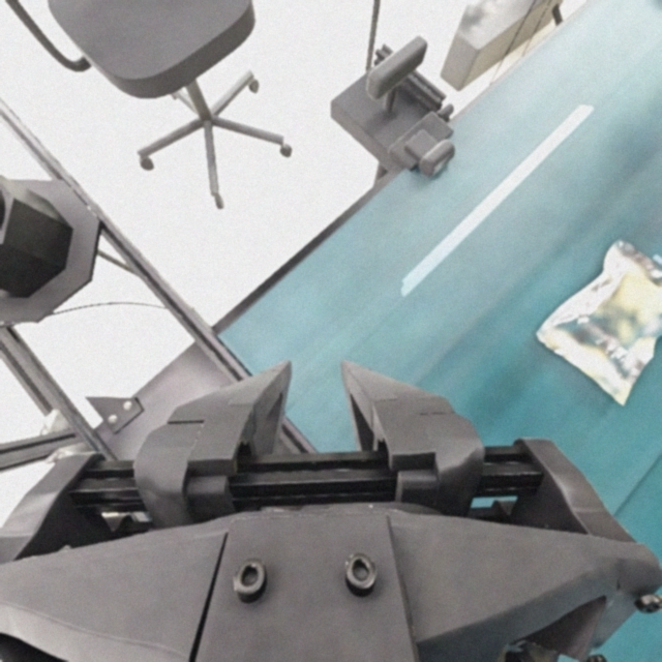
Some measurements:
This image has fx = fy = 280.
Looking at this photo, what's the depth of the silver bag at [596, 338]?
0.335 metres
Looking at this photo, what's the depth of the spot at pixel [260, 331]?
0.342 metres
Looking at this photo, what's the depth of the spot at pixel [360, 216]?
0.370 metres
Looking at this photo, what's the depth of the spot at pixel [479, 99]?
0.411 metres
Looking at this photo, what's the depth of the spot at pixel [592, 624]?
0.055 metres
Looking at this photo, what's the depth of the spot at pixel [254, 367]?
0.333 metres
